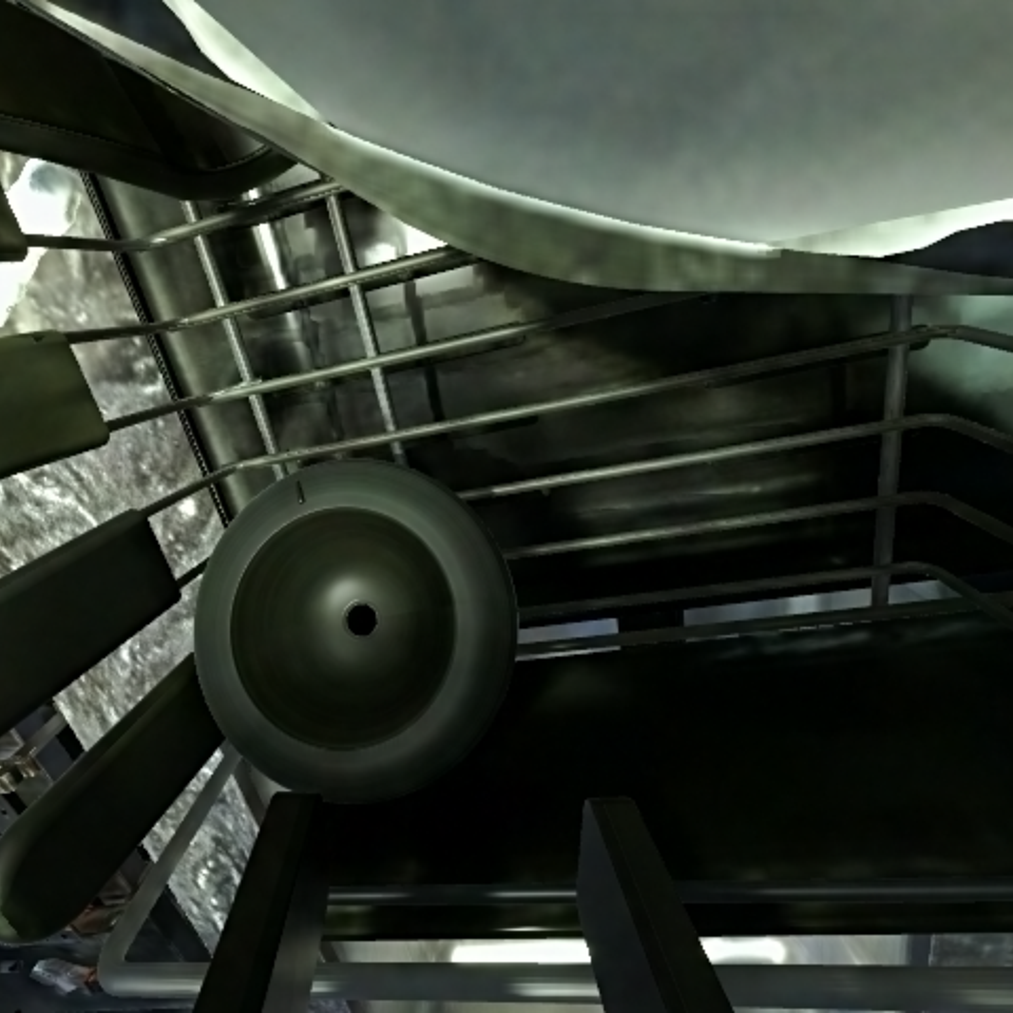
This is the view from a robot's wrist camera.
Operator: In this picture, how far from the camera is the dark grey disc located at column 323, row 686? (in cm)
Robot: Roughly 14.8 cm.
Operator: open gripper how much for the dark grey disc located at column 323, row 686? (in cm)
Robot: Approximately 8.6 cm.
